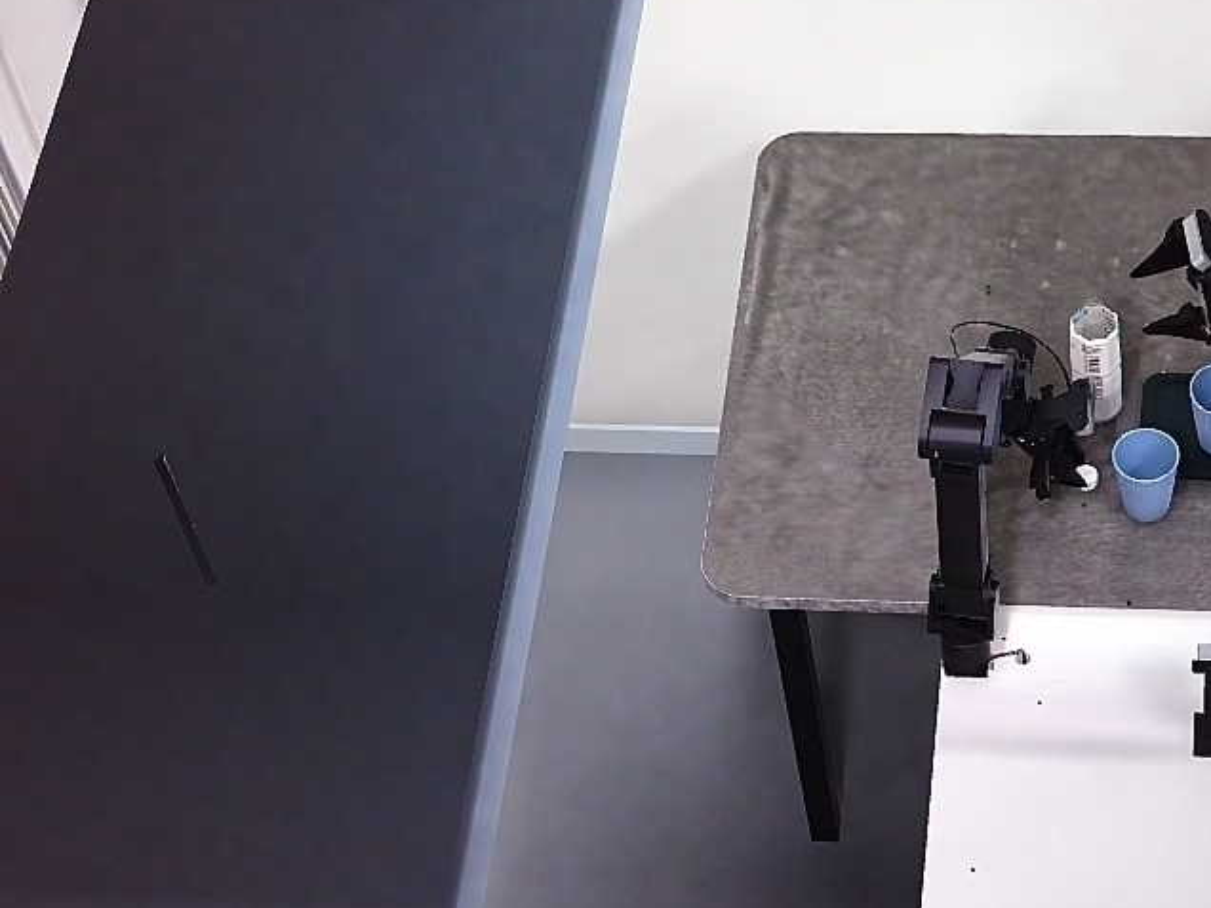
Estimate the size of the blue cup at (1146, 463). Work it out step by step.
Actual span ~ 11.9 cm
Endpoints: (1146, 428), (1146, 521)
Apparent span = 521 - 428 = 93 px
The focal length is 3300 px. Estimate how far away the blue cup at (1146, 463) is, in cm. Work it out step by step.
Depth = focal length * actual span / apparent span = 3300 * 11.9 / 93 = 422.3 cm
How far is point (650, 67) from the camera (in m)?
4.511
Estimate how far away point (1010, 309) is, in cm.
434.7
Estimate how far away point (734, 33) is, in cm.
443.8
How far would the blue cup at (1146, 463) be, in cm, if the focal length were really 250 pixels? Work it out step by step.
Depth = focal length * actual span / apparent span = 250 * 11.9 / 93 = 32.0 cm
